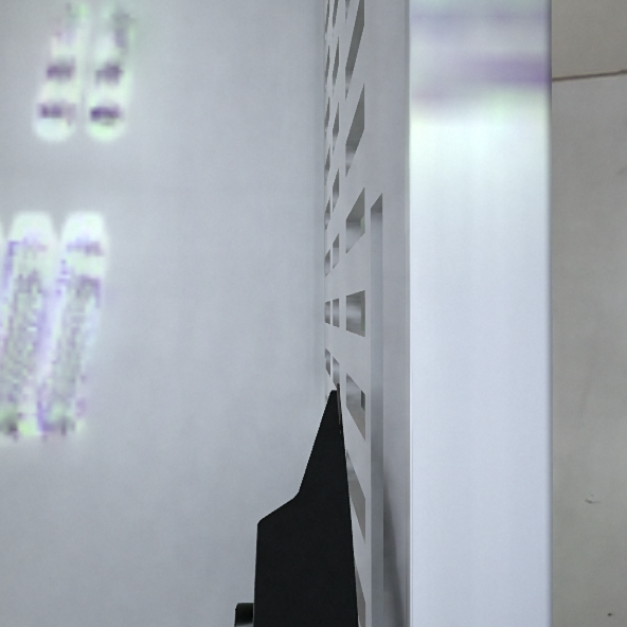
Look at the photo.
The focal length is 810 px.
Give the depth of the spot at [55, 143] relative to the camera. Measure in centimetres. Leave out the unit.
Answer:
37.1
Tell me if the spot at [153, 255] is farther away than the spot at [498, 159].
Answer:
yes
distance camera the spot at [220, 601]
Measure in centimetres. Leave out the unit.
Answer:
37.4
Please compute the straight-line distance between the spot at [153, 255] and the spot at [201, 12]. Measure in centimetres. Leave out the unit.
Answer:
11.5
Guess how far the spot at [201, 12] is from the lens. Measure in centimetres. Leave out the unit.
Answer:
37.3
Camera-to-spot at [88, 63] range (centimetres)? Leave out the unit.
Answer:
37.2
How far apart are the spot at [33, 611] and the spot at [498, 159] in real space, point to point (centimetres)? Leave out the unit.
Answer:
35.6
